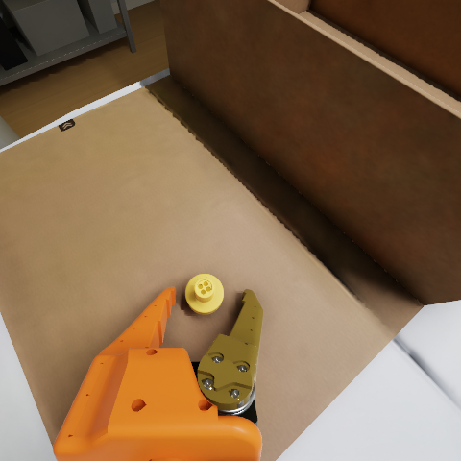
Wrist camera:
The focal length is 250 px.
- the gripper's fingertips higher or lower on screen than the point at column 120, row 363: higher
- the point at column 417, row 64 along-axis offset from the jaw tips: 16.9 cm
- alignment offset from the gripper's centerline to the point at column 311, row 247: right 8.7 cm, up 2.0 cm
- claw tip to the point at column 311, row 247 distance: 9.2 cm
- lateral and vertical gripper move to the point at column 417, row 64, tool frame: right 23.2 cm, up 16.4 cm
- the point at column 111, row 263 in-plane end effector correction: left 6.2 cm, up 1.2 cm
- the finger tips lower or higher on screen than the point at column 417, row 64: lower
